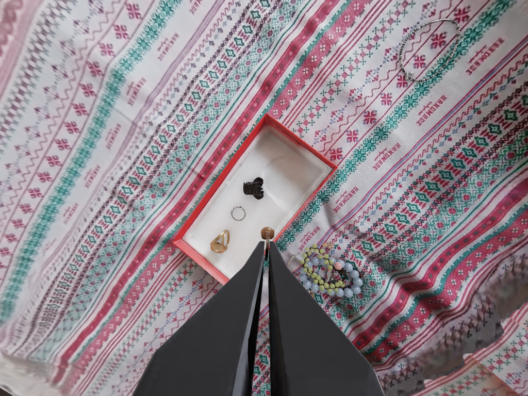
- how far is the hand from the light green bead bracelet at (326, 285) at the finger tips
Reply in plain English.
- About 16.2 centimetres.
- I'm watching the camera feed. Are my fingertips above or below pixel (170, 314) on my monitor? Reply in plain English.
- In the image, the fingertips are above pixel (170, 314).
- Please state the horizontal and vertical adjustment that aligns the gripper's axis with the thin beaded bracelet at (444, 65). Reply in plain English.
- To center the thin beaded bracelet at (444, 65) on the tool axis, the gripper moves 20.5 centimetres to the right and 13.5 centimetres up.
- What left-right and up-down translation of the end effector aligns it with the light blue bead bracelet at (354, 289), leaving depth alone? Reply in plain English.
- Go 11.6 centimetres to the right and 12.4 centimetres down.
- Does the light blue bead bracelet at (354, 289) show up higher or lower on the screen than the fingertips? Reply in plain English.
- The light blue bead bracelet at (354, 289) is lower in the photo.
